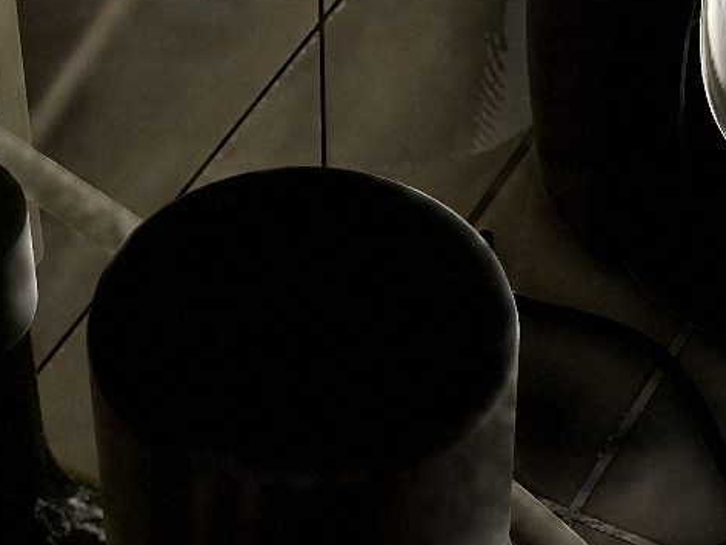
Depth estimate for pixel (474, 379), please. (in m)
0.463
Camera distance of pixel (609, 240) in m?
0.931
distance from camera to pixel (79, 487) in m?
0.589
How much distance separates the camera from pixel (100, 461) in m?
0.484
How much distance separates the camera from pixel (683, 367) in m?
0.914
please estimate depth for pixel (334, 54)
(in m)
0.806
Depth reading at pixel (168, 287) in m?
0.475
